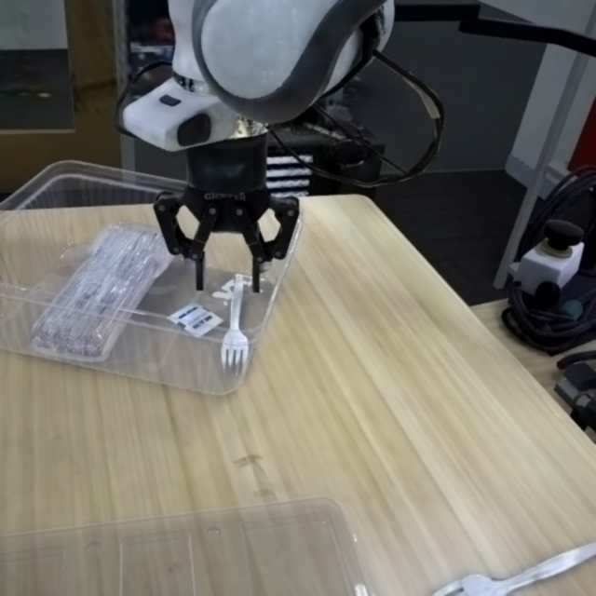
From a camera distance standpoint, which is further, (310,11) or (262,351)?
(262,351)

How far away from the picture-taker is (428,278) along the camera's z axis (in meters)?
0.748

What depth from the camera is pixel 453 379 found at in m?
0.603

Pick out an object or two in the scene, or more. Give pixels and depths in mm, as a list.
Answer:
- emergency stop switch [562,258]: 856 mm
- fork [234,307]: 643 mm

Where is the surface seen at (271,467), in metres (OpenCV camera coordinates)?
(-0.021, 0.133, 0.490)

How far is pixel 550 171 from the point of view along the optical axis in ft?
7.078

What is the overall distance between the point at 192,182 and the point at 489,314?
0.487 meters

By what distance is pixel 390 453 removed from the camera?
51.6cm

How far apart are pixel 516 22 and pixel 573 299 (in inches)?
16.33

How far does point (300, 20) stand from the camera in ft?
1.187

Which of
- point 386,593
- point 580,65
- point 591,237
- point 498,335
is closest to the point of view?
point 386,593

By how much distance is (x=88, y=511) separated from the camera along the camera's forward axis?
438 millimetres

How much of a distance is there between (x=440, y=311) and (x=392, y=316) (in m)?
0.060

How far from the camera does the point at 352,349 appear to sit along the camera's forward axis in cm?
62.1

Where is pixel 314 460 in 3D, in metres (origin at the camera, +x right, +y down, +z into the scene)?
(0.013, 0.130, 0.500)

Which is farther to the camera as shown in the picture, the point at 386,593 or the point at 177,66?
the point at 177,66

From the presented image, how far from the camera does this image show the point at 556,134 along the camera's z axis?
2.110 m

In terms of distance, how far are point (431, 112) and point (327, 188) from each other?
2.009m
